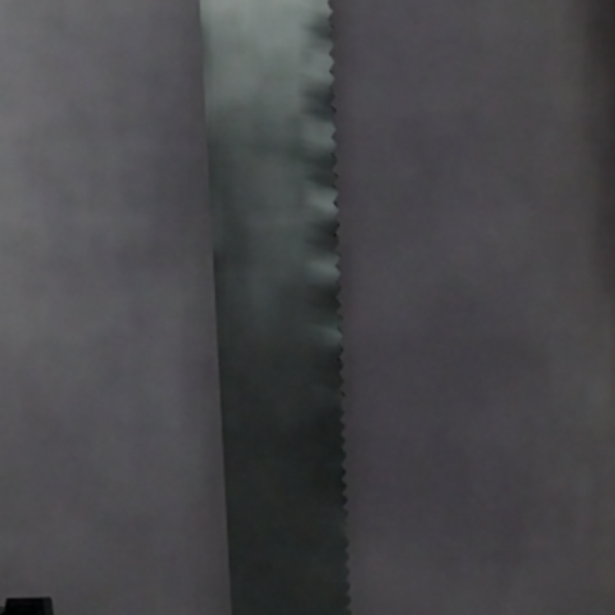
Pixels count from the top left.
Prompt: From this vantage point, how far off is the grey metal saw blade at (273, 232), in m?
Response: About 0.118 metres from the camera.

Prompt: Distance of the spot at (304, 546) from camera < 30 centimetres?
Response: Yes

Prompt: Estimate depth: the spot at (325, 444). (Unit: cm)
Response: 12.4 centimetres or so.

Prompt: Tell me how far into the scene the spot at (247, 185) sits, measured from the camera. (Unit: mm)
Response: 117 millimetres or so.

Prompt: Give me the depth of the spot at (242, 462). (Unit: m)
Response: Maybe 0.125 metres.

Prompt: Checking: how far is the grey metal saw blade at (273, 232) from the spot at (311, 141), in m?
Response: Somewhere around 0.009 metres.

